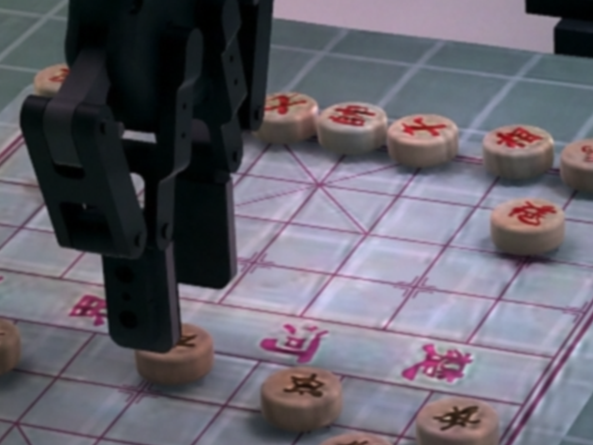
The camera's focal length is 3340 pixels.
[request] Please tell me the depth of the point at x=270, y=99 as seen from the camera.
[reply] 1212 mm
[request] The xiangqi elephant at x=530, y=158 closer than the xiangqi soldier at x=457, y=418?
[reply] No
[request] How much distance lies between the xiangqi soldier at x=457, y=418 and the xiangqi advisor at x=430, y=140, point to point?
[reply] 192 mm
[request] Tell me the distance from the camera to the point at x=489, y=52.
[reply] 1271 mm
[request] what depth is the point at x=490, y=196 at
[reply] 1161 mm
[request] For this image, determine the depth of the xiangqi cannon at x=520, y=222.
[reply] 1117 mm
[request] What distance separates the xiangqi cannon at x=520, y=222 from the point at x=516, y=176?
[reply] 52 mm
